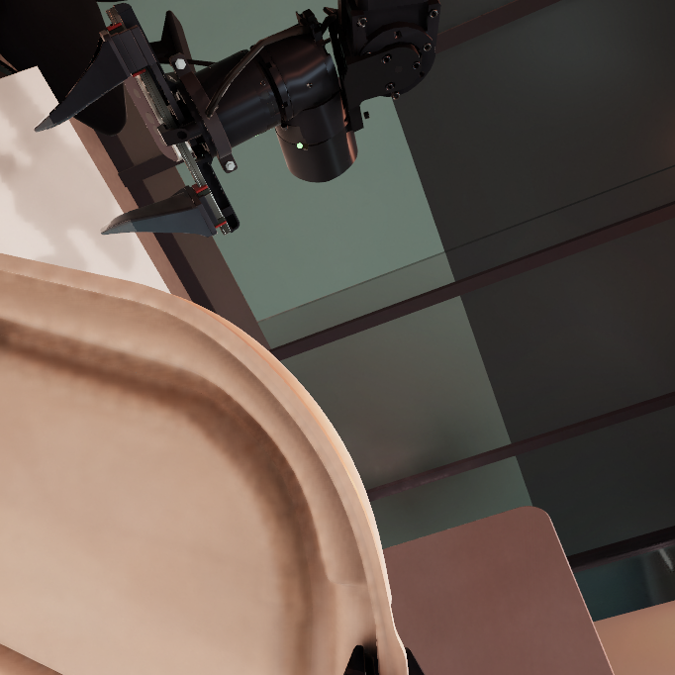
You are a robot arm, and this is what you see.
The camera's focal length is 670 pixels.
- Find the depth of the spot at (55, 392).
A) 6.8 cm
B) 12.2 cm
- B)
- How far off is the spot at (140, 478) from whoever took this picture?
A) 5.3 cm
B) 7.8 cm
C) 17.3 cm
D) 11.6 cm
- D)
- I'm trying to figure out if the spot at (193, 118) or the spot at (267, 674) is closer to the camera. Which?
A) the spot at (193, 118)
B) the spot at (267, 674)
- B)
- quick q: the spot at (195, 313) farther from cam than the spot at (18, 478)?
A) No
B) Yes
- A)
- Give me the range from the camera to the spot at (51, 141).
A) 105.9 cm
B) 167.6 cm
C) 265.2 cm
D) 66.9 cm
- D)
